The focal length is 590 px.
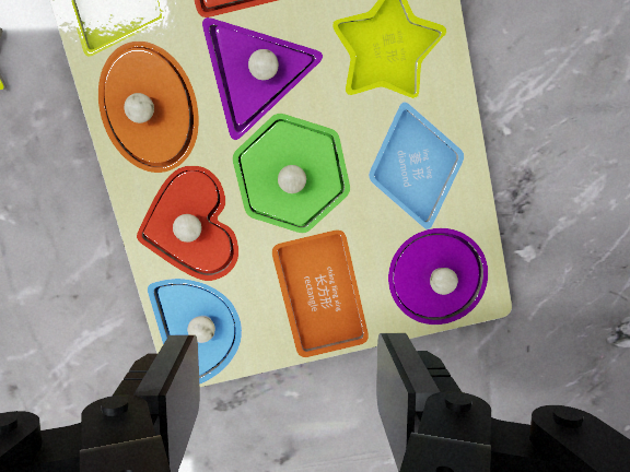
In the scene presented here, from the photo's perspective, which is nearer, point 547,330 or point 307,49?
point 307,49

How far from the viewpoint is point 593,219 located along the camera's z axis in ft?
0.98

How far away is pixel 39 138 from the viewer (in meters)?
0.28

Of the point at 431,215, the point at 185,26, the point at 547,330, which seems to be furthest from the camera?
the point at 547,330

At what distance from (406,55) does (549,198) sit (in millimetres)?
100

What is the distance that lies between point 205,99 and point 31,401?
0.592 feet

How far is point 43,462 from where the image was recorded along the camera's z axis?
3.98 inches

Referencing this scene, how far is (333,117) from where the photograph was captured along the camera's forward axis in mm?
276

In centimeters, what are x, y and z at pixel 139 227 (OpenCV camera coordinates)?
(-8.5, -0.4, 28.2)

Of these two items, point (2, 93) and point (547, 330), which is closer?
point (2, 93)

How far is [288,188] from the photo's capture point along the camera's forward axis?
10.68 inches

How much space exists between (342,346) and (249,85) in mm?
136

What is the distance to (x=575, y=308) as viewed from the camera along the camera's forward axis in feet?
1.01

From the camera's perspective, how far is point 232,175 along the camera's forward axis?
0.915 feet

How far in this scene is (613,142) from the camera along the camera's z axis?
0.29 m

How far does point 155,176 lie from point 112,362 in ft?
0.33

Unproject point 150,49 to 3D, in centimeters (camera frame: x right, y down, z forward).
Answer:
(-7.6, -8.6, 26.9)
